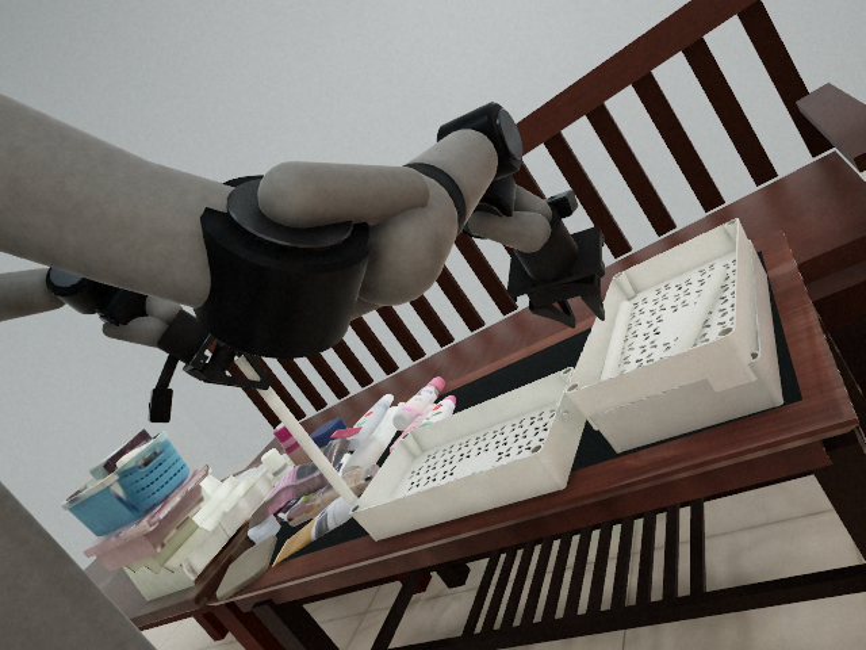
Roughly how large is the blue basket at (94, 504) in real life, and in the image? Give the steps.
True span ~ 21.5 cm
Opposite edges: (81, 521), (174, 448)
Span in the image = sqrt((174 - 81)**2 + (521 - 448)**2) = 118 px
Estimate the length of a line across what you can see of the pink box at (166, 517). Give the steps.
True span ~ 23.5 cm
Opposite edges: (102, 563), (205, 490)
Span in the image = sqrt((205 - 102)**2 + (563 - 490)**2) = 126 px
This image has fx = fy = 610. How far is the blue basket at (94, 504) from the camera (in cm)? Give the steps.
Depth = focal length * true span / span in the image = 610 * 21.5 / 118 = 111.1 cm
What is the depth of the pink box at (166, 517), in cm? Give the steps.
Depth = focal length * true span / span in the image = 610 * 23.5 / 126 = 113.8 cm
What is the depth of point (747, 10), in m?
1.332
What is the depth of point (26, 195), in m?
0.285
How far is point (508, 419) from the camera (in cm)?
90.4
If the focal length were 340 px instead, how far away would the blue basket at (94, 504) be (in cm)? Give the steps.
Depth = focal length * true span / span in the image = 340 * 21.5 / 118 = 61.9 cm
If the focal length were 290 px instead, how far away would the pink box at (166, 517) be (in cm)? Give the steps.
Depth = focal length * true span / span in the image = 290 * 23.5 / 126 = 54.1 cm
